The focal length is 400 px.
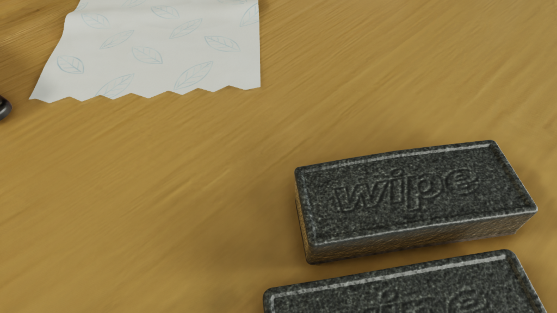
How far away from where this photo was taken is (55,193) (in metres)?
0.269

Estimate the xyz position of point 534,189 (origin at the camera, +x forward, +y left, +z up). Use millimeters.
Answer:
(250, -159, -20)

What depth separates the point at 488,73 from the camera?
0.321 meters

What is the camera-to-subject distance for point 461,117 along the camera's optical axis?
0.959 ft

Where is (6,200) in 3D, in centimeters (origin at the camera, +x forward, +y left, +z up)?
(26.8, 18.1, -2.9)

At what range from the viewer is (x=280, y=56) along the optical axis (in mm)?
350

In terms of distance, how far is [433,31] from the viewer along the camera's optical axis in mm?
361

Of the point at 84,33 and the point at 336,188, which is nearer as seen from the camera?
the point at 336,188

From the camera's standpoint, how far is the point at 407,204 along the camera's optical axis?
8.40 inches

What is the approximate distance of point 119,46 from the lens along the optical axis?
37.0 centimetres

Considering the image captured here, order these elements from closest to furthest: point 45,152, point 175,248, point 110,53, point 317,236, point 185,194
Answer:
point 317,236, point 175,248, point 185,194, point 45,152, point 110,53

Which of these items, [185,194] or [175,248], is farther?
[185,194]

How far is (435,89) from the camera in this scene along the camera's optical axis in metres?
0.313

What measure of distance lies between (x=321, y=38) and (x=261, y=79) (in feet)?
0.244

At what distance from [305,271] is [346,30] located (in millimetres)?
235

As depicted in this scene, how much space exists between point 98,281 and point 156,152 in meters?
0.096

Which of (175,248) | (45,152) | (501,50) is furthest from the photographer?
(501,50)

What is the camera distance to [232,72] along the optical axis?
1.101 feet

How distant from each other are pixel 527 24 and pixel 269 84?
239 millimetres

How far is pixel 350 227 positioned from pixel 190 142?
14.0 centimetres

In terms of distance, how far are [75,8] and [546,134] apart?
44.6 centimetres

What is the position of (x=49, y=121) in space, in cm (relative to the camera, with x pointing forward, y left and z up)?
(31.4, 17.8, 2.7)

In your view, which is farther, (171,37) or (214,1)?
(214,1)
